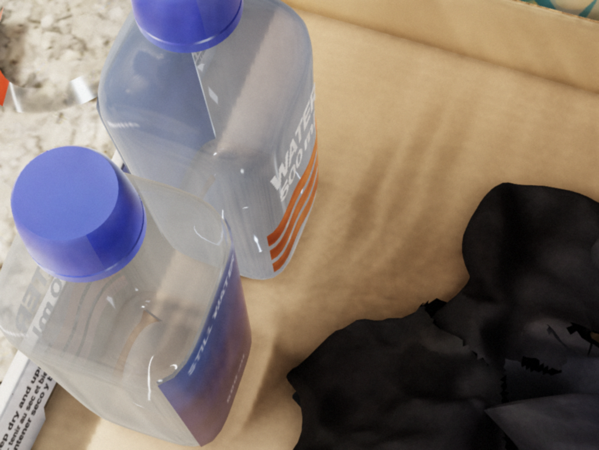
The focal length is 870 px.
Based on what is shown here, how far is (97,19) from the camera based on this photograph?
0.447 m

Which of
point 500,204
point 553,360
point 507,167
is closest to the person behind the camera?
point 553,360

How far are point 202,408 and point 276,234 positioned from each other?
74mm

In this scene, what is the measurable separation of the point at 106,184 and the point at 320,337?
18.7cm

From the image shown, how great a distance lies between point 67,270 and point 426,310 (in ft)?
0.648

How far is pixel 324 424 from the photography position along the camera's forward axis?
342 millimetres

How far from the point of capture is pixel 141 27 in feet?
0.796

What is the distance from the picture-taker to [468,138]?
1.348 ft

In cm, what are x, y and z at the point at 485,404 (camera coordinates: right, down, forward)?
(7.0, 6.7, 32.4)

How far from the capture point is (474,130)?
1.353 feet

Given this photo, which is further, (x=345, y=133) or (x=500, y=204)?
(x=345, y=133)

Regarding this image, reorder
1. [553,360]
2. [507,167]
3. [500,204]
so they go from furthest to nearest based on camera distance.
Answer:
[507,167], [500,204], [553,360]

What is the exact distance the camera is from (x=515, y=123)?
1.356 feet

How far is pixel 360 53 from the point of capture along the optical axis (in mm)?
430

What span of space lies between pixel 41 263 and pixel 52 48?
0.254 metres

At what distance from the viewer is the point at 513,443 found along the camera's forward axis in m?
0.350

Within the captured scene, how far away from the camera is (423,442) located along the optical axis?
0.309m

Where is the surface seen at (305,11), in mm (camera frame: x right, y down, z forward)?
(3, -109, 442)

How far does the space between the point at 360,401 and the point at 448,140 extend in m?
0.136

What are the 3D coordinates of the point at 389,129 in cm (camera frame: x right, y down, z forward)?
(4.3, -4.5, 41.3)

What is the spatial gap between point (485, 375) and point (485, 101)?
14.7cm

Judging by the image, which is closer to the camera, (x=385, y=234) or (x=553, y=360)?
(x=553, y=360)

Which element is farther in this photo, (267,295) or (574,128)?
(574,128)
